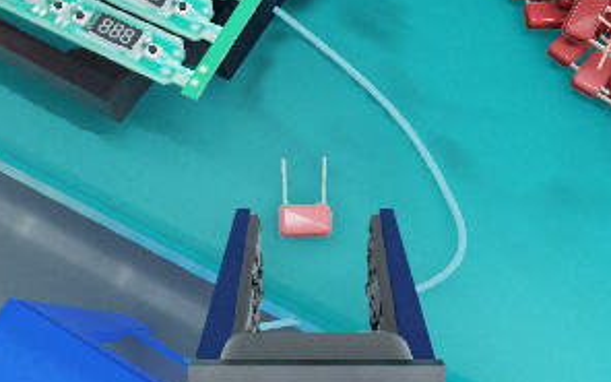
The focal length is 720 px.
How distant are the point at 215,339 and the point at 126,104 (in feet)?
0.36

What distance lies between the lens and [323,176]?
0.762 ft

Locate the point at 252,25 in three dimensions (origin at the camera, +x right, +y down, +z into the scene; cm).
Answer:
(-1.8, -5.7, 24.5)

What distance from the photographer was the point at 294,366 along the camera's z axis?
3.04 inches

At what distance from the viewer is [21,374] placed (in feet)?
1.69

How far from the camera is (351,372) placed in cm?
7.7

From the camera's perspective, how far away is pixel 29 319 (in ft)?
1.73

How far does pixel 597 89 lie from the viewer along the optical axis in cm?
23.8

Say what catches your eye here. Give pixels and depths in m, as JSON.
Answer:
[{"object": "red capacitor", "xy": [320, 215], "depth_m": 0.225}]

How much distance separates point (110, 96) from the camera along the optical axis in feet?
0.72

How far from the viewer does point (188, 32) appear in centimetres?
21.8

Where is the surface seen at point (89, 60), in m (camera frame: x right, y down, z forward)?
(-0.068, -0.041, 0.228)
